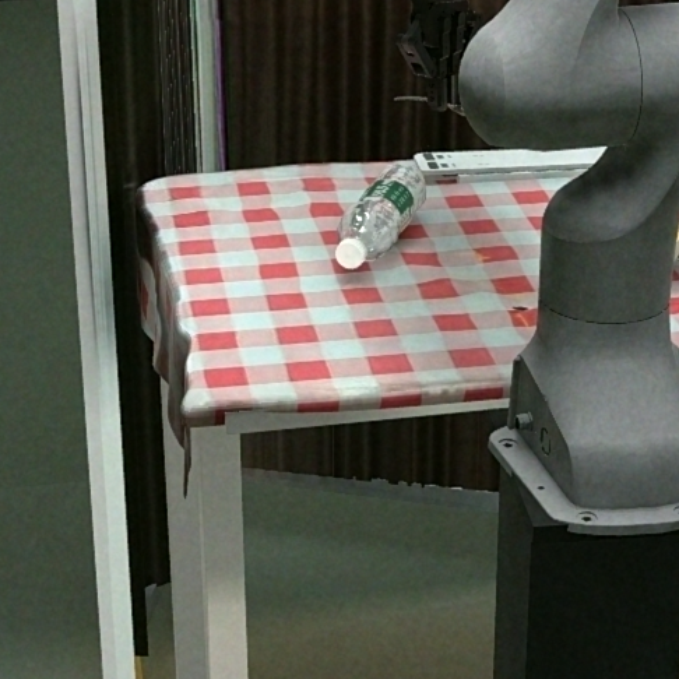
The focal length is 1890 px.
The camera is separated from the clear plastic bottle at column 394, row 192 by 2.07 meters.
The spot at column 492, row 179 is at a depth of 2.25 meters.
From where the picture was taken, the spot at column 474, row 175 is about 2.24 meters away.
